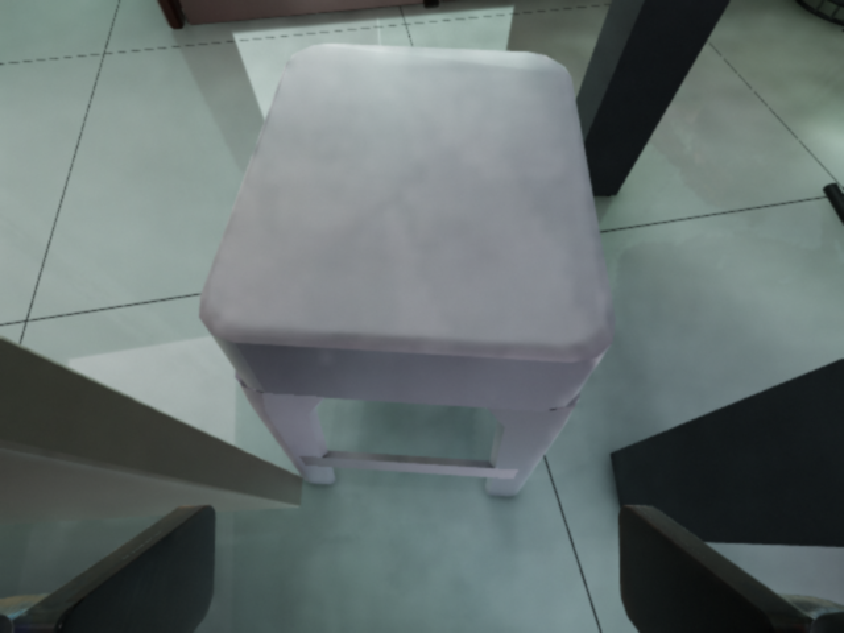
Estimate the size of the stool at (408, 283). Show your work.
Physical span ≈ 42.0 cm
Edges: (400, 471), (419, 47)
Span in pixels = √((419 − 400)² + (471 − 47)²) = 424 px
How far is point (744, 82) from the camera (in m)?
1.028
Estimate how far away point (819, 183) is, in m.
0.864
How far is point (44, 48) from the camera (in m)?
1.072
